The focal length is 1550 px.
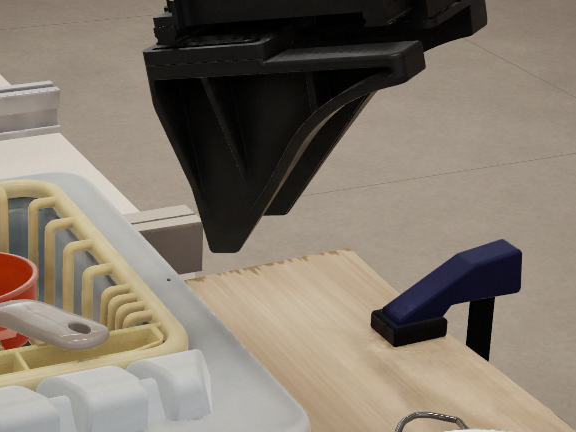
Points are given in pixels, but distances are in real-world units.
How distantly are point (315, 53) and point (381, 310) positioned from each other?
0.29m

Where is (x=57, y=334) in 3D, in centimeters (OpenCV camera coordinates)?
(-8.5, 4.4, 57.4)

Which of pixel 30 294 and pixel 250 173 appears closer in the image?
pixel 250 173

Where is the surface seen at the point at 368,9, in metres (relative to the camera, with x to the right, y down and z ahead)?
(0.027, -0.069, 0.515)

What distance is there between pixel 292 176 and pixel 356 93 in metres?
0.10

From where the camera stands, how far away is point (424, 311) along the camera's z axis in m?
0.79

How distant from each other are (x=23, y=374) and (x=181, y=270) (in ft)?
1.00

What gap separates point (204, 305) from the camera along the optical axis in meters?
0.63

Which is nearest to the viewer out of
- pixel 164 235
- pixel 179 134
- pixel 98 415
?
pixel 98 415

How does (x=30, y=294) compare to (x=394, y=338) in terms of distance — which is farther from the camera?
(x=394, y=338)

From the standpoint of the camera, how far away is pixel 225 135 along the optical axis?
0.56 m

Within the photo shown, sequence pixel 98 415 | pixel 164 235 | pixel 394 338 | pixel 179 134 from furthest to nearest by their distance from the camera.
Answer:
1. pixel 164 235
2. pixel 394 338
3. pixel 179 134
4. pixel 98 415

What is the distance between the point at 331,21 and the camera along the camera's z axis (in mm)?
548

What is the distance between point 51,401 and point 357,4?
169 mm

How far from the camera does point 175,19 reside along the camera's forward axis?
542mm

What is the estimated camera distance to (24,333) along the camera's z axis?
1.929 feet

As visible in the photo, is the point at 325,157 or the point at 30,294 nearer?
the point at 325,157

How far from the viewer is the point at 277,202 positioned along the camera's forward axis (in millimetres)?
624

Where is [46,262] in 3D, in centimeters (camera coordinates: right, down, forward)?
(-10.8, 2.1, 69.4)

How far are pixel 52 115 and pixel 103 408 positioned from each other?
54.5 cm

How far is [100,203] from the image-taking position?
2.379ft

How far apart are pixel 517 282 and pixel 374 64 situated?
0.32 m

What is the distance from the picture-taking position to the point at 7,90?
3.396 feet
